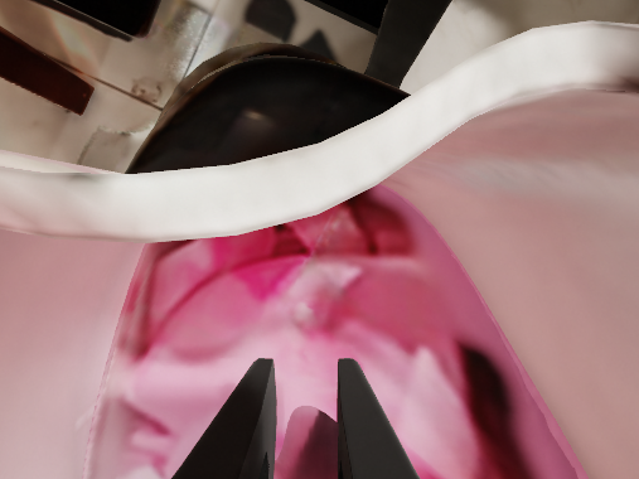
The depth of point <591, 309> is 9.5 cm.
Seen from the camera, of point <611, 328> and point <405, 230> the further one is point <405, 230>.
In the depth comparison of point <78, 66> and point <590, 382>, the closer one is point <590, 382>.
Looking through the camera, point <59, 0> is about 66.3 cm away.
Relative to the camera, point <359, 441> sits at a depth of 6.5 cm.
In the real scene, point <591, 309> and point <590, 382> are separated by 2.1 cm, point to point.
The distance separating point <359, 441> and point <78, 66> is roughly 80.8 cm.
